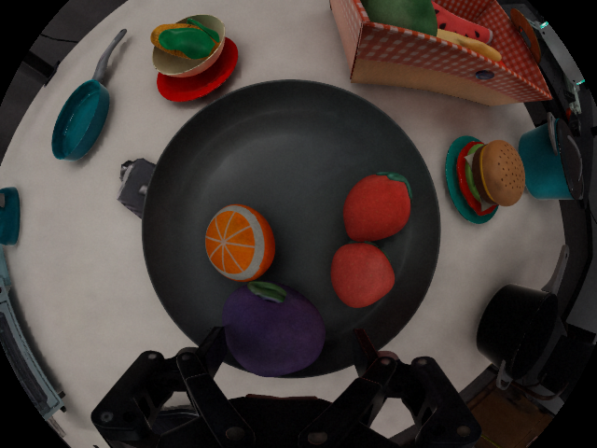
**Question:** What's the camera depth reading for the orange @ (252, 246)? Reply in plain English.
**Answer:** Close to 143mm.

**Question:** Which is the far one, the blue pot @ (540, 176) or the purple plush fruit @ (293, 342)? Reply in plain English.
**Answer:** My answer is the blue pot.

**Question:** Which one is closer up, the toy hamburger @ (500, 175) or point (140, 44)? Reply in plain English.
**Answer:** The nearer one is the toy hamburger @ (500, 175).

